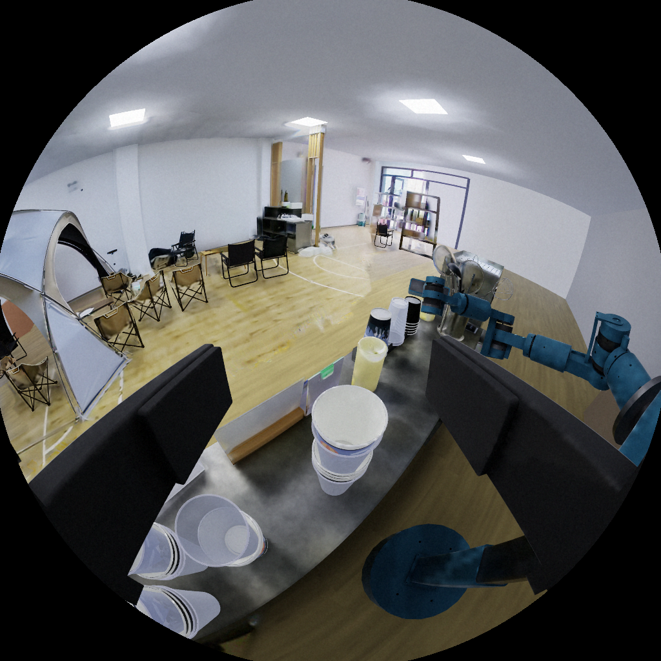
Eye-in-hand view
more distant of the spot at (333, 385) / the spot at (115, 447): The spot at (333, 385)
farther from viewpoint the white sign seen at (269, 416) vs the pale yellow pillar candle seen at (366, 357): The pale yellow pillar candle
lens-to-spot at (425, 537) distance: 30.9in
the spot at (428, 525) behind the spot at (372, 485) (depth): 17.0in
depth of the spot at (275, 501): 14.4in
